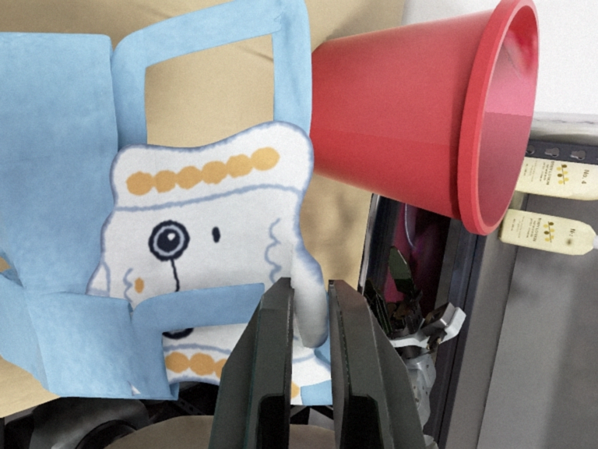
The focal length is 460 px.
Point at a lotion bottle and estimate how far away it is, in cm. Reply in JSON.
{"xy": [541, 236], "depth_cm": 88.5}
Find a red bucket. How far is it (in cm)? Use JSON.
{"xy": [468, 88], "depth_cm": 51.6}
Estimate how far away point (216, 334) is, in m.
0.176
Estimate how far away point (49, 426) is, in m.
0.504
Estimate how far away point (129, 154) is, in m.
0.186
